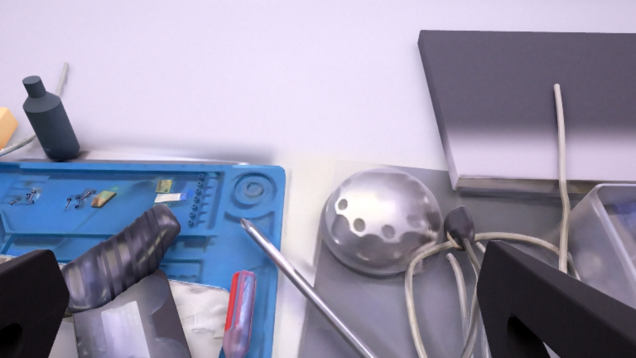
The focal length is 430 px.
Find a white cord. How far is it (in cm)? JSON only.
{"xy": [562, 250], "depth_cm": 28.2}
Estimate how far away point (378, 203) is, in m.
0.28
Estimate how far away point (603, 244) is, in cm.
26.1
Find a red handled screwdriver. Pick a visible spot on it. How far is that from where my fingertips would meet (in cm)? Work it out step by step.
Where the fingertips would meet: pixel (269, 269), depth: about 9.1 cm
Red handled screwdriver: pixel (243, 318), depth: about 25.0 cm
Ahead = object depth - fingertip depth = 25.0 - 9.1 = 15.9 cm
Right of the fingertips: about -3.3 cm
Down from the fingertips: about 6.2 cm
Distance = sqrt(ahead^2 + right^2 + down^2) = sqrt(15.9^2 + (-3.3)^2 + 6.2^2) = 17.4 cm
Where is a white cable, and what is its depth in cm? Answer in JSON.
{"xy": [26, 140], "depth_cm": 35.5}
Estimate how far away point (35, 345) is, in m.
0.08
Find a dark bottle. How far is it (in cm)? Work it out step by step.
Pixel: (54, 127)
Edges: (28, 76), (68, 158)
Apparent span = sqrt((68 - 28)^2 + (158 - 76)^2) = 91 px
Real span: about 7.0 cm
Distance = focal length * real span / apparent span = 430 * 7.0 / 91 = 33.1 cm
